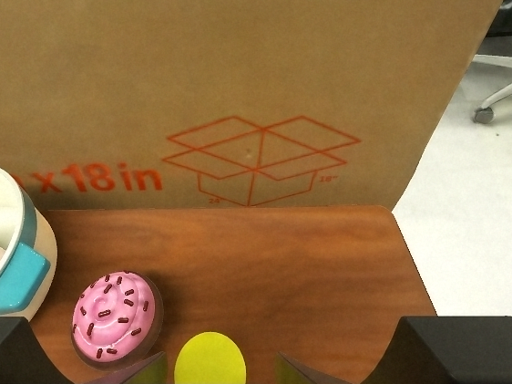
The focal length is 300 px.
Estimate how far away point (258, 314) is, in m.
0.191
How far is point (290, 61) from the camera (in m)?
0.196
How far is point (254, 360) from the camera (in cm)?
17.5
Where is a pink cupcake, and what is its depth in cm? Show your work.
Location: (116, 312)
Endpoints: (85, 289), (148, 352)
Size in the image = √((148 - 85)² + (352 - 289)²) = 89 px
Real size ≈ 4.7 cm
Depth = focal length × real size / size in the image = 300 × 4.7 / 89 = 15.8 cm
